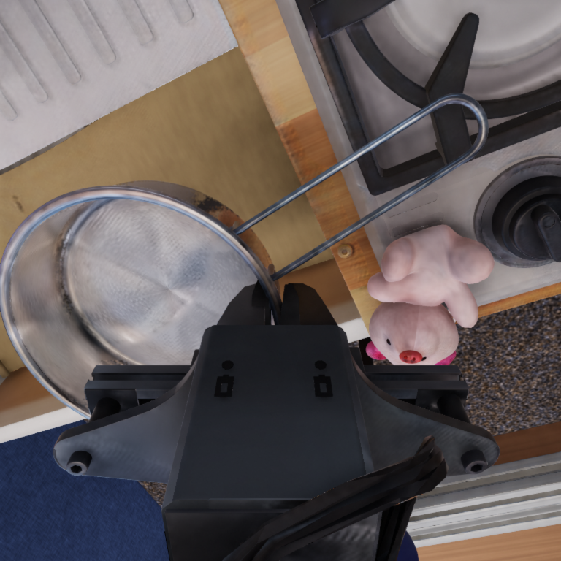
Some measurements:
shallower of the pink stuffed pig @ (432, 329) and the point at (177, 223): the point at (177, 223)
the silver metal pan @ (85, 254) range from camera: 7.1 in
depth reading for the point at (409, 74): 7.1 in
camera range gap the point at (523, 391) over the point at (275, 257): 23.7 in
